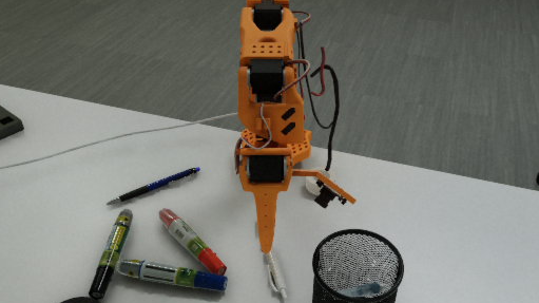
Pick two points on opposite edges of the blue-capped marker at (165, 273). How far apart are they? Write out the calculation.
Actual span ≈ 9.7 cm
Endpoints: (115, 264), (194, 279)
Span in pixels = √((194 - 115)² + (279 - 264)²) = 80 px
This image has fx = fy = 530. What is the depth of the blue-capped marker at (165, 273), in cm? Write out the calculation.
Distance from the camera = focal length × actual span / span in pixels = 530 × 9.7 / 80 = 64.3 cm
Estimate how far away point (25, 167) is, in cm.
77.3
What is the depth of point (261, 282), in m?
0.619
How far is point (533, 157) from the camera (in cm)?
207.3
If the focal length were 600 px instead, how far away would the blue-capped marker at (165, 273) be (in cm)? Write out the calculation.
Distance from the camera = focal length × actual span / span in pixels = 600 × 9.7 / 80 = 72.8 cm
